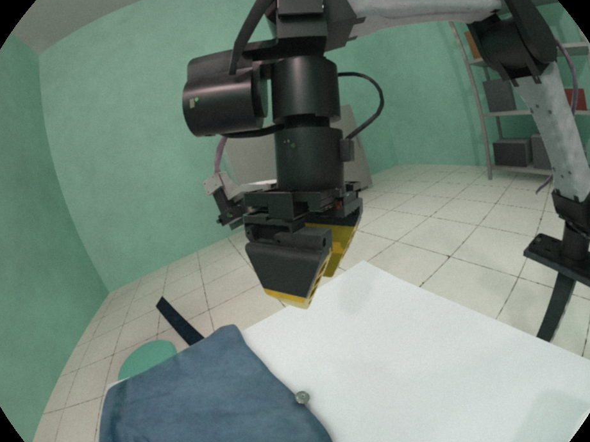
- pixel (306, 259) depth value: 149 mm.
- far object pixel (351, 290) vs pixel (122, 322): Pixel (122, 322).
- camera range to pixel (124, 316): 1307 mm.
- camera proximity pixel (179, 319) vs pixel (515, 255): Pixel (515, 255).
